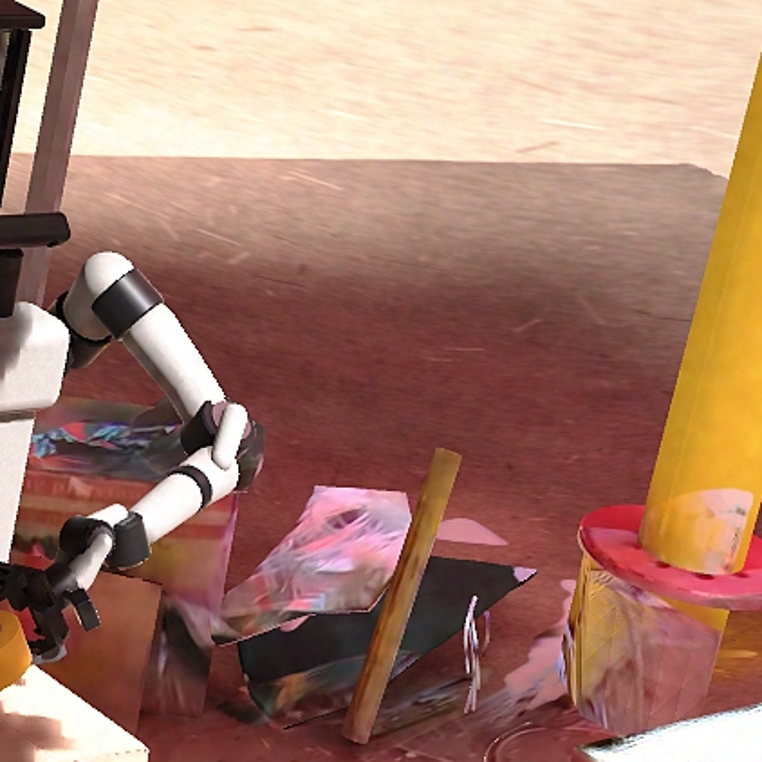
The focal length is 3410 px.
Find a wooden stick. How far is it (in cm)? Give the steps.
Position in the image: (430, 508)
Edge pixels: (353, 740), (449, 450)
Size in the image = sqrt((449 - 353)^2 + (740 - 450)^2) = 305 px
Physical size ≈ 49.8 cm
Depth = focal length * physical size / size in the image = 3410 * 49.8 / 305 = 556.8 cm
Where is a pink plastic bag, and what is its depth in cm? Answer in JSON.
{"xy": [298, 580], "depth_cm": 545.1}
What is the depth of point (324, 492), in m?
5.696
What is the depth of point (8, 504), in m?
4.771
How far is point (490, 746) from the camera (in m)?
5.656
